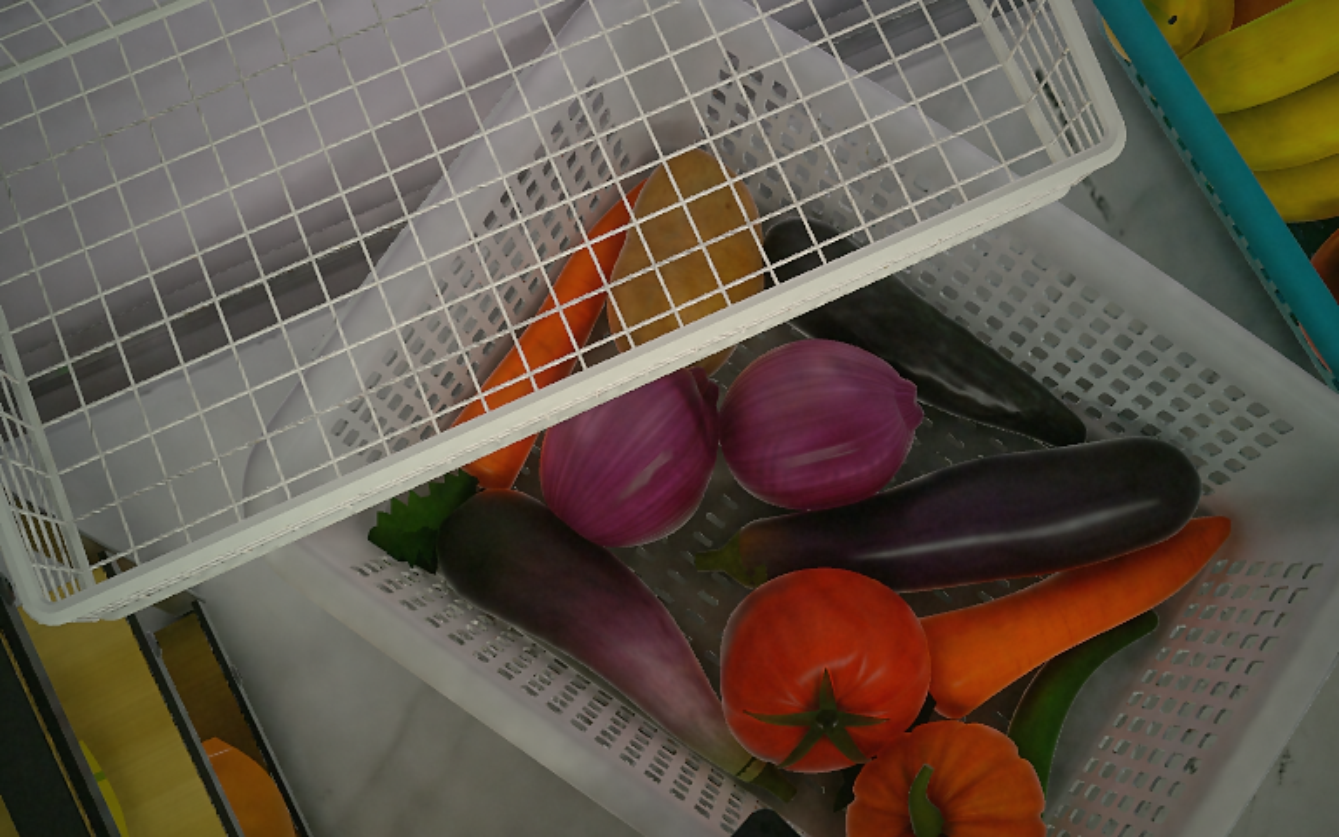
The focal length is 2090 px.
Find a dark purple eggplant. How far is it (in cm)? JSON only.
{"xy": [1151, 492], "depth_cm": 78.0}
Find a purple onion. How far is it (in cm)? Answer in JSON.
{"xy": [834, 414], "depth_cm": 76.7}
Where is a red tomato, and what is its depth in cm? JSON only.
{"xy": [839, 701], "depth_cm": 75.5}
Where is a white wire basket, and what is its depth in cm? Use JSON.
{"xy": [299, 508], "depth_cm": 43.7}
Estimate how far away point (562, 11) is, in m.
0.76
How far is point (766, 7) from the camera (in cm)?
86.0
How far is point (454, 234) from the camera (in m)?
0.74
